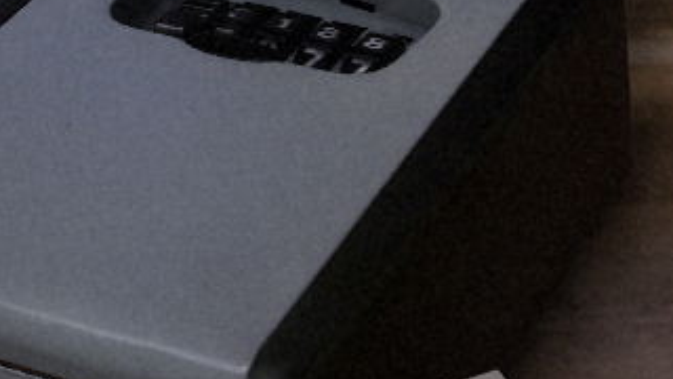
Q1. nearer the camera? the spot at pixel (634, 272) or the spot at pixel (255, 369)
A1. spot at pixel (255, 369)

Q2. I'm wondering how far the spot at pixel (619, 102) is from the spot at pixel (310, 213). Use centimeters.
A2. 8.0

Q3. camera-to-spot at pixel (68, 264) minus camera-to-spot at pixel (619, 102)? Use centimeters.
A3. -6.9

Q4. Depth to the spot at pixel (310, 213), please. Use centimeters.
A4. 24.9

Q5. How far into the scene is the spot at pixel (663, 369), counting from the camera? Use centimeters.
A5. 28.5

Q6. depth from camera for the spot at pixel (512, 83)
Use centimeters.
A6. 27.3

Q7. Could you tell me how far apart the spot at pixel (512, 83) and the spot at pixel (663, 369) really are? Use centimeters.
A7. 4.7

